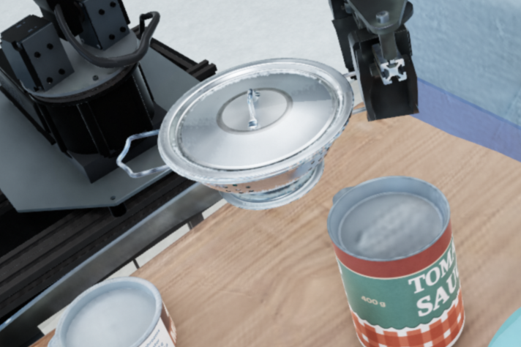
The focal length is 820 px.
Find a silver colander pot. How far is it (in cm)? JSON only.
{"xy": [287, 183], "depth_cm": 39.3}
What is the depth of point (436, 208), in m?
0.443
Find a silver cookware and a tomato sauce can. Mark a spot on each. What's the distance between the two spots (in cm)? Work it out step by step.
Silver cookware: at (274, 134), depth ~ 39.5 cm
Tomato sauce can: at (416, 312), depth ~ 43.1 cm
Offset across the image ~ 12.0 cm
Depth offset = 43.1 - 39.5 = 3.6 cm
Total distance = sqrt(offset across the image**2 + depth offset**2) = sqrt(12.0**2 + 3.6**2) = 12.5 cm
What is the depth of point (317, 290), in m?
0.514
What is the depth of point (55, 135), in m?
0.682
